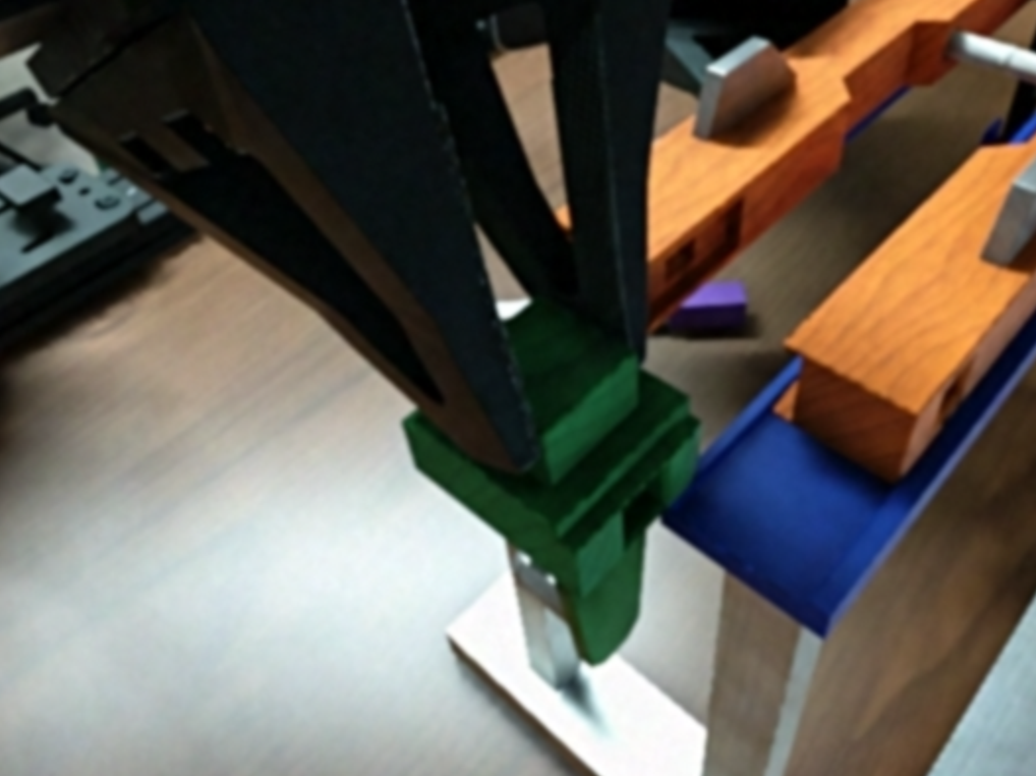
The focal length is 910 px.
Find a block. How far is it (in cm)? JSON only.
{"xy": [637, 427], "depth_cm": 15.0}
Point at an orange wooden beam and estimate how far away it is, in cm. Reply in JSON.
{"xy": [728, 156], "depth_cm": 20.4}
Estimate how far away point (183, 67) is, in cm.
8.7
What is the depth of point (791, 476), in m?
0.17
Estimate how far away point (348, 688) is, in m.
0.29
